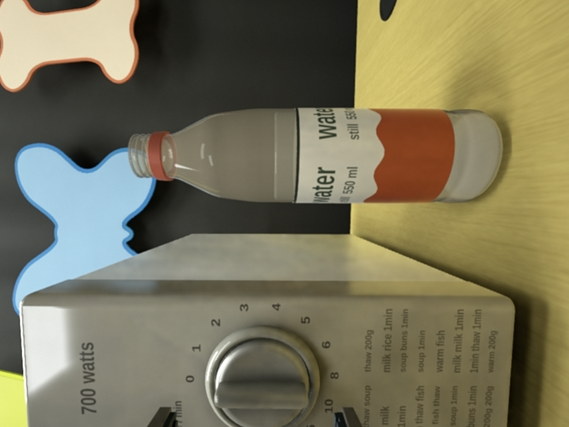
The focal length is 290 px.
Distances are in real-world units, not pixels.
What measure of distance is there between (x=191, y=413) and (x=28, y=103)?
752 millimetres

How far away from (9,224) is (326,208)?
65.9 cm

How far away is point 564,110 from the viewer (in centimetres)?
13.6

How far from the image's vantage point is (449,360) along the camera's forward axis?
0.14 metres

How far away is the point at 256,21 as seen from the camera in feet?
1.93

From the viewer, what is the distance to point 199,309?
0.433 ft

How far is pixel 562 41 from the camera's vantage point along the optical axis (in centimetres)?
13.8

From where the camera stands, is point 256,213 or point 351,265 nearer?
point 351,265

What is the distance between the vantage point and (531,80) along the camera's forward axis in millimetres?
154

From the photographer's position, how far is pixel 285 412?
12.8 centimetres

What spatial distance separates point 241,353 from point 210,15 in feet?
2.17

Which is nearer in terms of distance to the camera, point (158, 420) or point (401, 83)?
point (158, 420)

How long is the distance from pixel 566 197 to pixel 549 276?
1.47 inches

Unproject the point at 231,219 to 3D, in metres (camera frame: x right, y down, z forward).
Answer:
(-0.104, 0.014, 0.564)

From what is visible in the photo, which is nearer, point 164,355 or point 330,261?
point 164,355

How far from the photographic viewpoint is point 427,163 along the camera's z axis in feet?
0.54

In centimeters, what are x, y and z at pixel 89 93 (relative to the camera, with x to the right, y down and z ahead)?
(-40.3, -24.7, 59.5)
